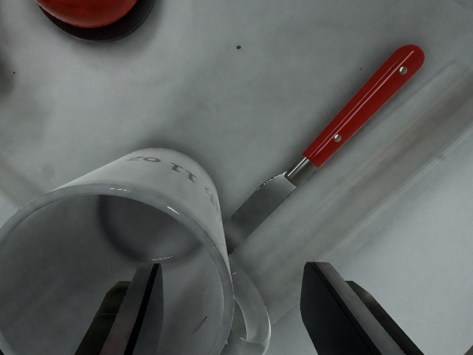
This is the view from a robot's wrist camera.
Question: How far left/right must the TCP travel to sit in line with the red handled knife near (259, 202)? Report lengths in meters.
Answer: Roughly 0.027 meters to the right.

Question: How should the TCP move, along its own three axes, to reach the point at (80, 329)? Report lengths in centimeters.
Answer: Shift 6.2 centimeters to the left, 3.5 centimeters down and 1.8 centimeters forward.

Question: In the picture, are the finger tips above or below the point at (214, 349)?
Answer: The finger tips appear above the point at (214, 349) in the picture.

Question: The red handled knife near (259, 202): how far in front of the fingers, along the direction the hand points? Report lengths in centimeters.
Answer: That'd be 8.8 centimeters.

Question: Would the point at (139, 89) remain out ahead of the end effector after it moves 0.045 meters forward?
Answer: Yes

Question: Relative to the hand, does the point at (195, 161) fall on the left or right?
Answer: Hmm, left.

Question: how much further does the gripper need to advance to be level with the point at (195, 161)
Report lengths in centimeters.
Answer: Approximately 9.0 centimeters.

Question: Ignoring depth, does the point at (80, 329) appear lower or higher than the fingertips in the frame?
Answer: The point at (80, 329) is lower in the frame.

